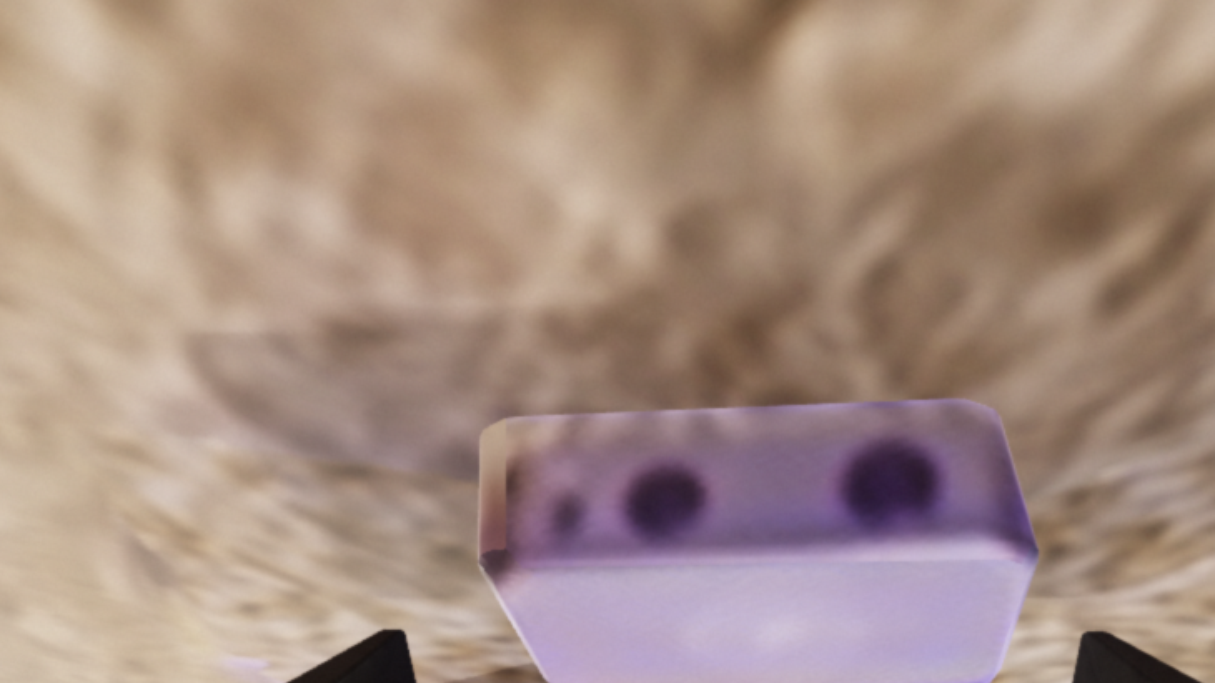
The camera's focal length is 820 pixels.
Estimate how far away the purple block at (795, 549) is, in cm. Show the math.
Physical size ~ 6.8 cm
Edges: (477, 558), (1036, 543)
Apparent size = sqrt((1036 - 477)**2 + (558 - 543)**2) = 559 px
Depth = focal length * physical size / apparent size = 820 * 6.8 / 559 = 10.0 cm
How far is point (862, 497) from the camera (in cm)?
10.3
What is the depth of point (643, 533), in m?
0.103
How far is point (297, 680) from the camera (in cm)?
9.2
